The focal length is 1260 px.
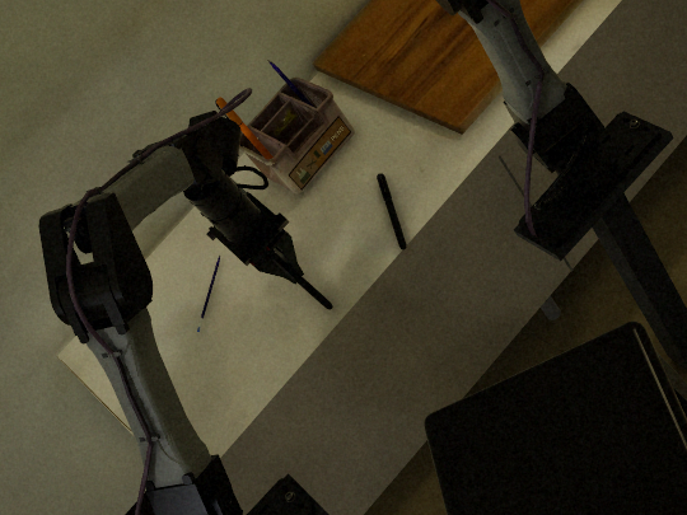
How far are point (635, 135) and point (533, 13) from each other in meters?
0.317

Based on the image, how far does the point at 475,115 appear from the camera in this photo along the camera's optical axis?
5.669 feet

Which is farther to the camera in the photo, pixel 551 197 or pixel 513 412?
pixel 551 197

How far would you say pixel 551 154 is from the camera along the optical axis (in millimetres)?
1495

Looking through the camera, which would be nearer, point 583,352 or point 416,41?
point 583,352

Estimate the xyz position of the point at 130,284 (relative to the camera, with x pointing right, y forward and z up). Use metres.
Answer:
(-0.223, 1.313, -0.028)

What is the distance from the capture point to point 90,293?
1310mm

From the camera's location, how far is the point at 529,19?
1775 mm

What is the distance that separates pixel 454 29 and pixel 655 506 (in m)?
0.830

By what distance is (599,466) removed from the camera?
1.327m

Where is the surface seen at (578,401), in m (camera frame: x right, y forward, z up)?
(0.258, 1.385, -0.158)

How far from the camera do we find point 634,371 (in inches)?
54.03

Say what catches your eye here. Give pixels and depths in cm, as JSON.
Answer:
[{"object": "plastic pen holder", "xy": [293, 149], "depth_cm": 181.6}]

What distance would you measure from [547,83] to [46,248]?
0.584m

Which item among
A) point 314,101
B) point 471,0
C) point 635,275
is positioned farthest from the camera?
point 314,101

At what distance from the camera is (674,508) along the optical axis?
1.259 m

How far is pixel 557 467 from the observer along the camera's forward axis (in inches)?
53.14

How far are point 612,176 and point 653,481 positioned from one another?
1.315ft
